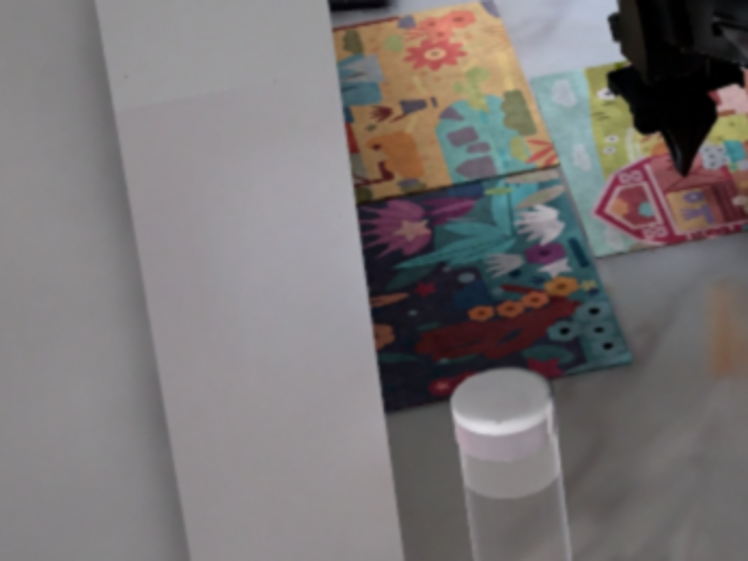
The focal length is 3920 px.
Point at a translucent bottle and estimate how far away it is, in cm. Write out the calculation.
Pixel: (501, 503)
Opposite edges: (470, 525), (566, 514)
Span in the image = √((566 − 470)² + (525 − 514)²) = 97 px
Actual span ≈ 6.9 cm
Depth = focal length × actual span ÷ span in the image = 3920 × 6.9 ÷ 97 = 278.8 cm
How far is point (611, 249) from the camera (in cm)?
329.0
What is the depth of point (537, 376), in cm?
276.7
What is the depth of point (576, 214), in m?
3.345
